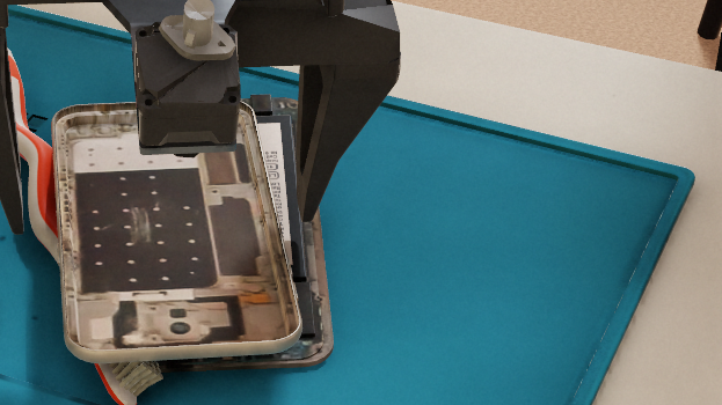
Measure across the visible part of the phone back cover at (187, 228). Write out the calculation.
Physical span ≈ 7.1 cm
Edge pixels: (58, 236), (280, 223)
Span in pixels = √((280 − 58)² + (236 − 223)²) = 222 px
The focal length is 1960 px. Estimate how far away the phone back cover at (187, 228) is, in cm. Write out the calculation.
Distance from the camera = focal length × physical span / span in pixels = 1960 × 7.1 / 222 = 62.7 cm
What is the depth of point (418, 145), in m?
0.691
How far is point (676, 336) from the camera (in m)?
0.617
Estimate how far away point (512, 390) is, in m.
0.596
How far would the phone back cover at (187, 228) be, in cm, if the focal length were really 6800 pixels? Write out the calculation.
Distance from the camera = focal length × physical span / span in pixels = 6800 × 7.1 / 222 = 217.5 cm
